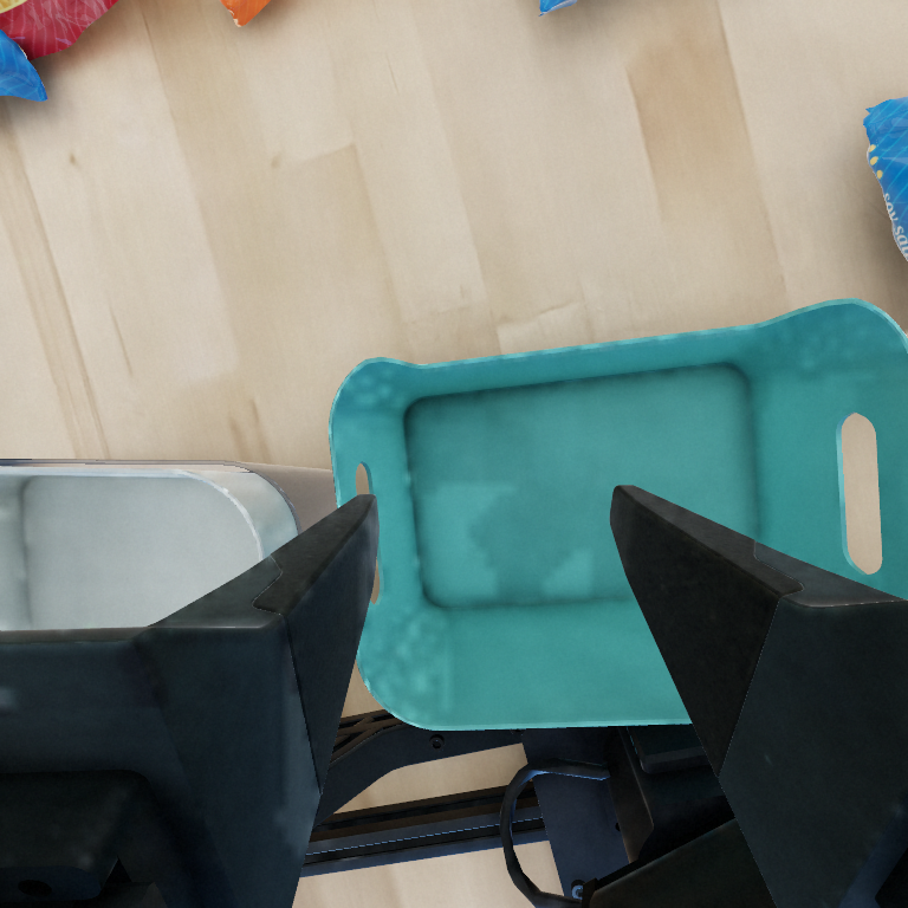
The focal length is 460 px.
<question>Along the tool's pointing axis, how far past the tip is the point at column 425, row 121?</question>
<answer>Approximately 18.9 centimeters.</answer>
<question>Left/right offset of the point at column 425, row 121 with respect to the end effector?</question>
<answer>Left 2.0 centimeters.</answer>
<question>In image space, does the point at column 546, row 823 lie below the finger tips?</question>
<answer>Yes.</answer>
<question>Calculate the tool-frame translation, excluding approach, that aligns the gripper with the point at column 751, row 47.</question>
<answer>Right 13.6 centimeters, then up 15.1 centimeters.</answer>
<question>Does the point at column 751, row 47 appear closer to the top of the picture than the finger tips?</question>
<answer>Yes.</answer>
